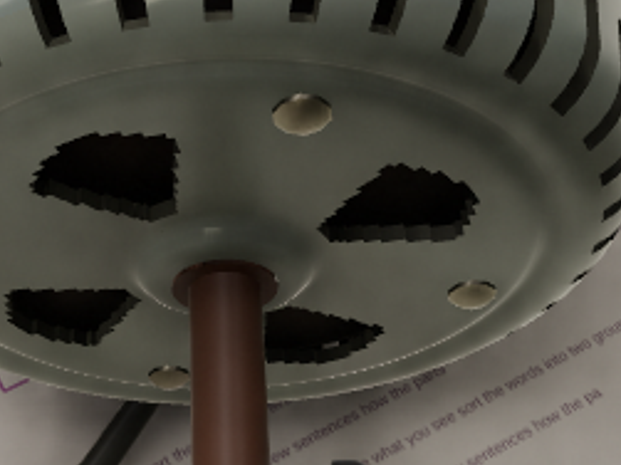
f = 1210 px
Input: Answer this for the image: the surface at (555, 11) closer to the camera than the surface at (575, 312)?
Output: yes
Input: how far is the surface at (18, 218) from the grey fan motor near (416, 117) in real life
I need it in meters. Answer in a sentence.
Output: Measured point to point, the grey fan motor near (416, 117) and the surface at (18, 218) are 0.043 m apart.
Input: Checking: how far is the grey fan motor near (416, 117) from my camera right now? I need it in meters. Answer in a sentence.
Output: From the viewpoint of this photo, the grey fan motor near (416, 117) is 0.116 m away.
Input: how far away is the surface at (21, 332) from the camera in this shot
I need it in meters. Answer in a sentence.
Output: The surface at (21, 332) has a depth from the camera of 0.150 m.
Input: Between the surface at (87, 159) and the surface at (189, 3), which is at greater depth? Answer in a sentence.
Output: From the camera's viewpoint, the farther of the surface at (87, 159) and the surface at (189, 3) is the surface at (87, 159).
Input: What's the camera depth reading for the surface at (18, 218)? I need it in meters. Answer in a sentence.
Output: The z-distance from the camera to the surface at (18, 218) is 0.127 m.
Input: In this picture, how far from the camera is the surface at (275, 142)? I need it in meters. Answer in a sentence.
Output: From the lens, the surface at (275, 142) is about 0.118 m away.
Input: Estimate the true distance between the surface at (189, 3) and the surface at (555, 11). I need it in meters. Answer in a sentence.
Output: The vector from the surface at (189, 3) to the surface at (555, 11) has a length of 0.035 m.
